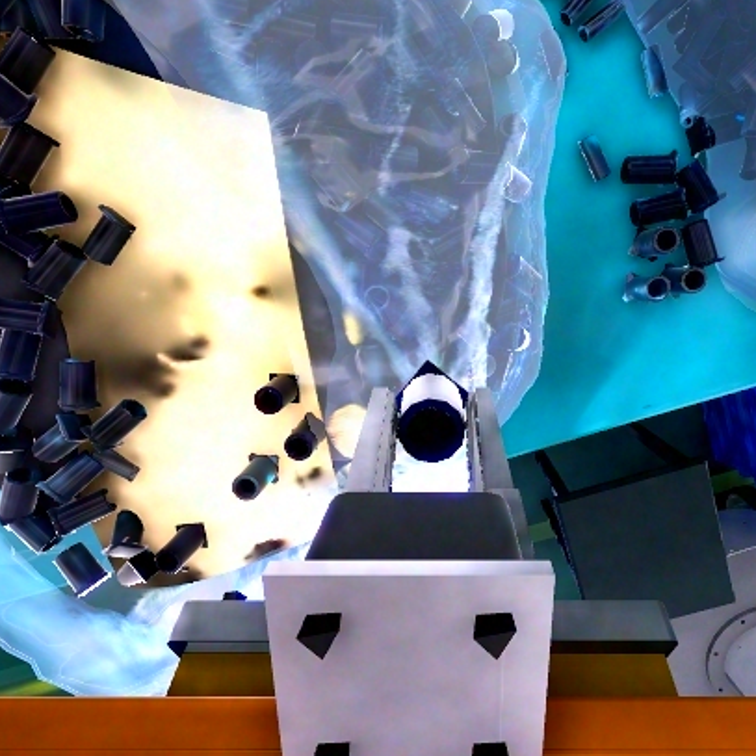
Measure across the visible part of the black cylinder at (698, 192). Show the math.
Physical span ≈ 3.3 cm
Edges: (688, 165), (704, 209)
Span in pixels = √((704 − 688)² + (209 − 165)²) = 47 px
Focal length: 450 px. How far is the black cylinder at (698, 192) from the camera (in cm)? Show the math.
Distance from the camera = focal length × physical span / span in pixels = 450 × 3.3 / 47 = 31.6 cm
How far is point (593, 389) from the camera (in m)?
0.370
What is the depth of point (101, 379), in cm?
31.7
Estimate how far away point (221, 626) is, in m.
0.071
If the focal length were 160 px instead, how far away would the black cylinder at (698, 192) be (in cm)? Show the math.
Distance from the camera = focal length × physical span / span in pixels = 160 × 3.3 / 47 = 11.2 cm
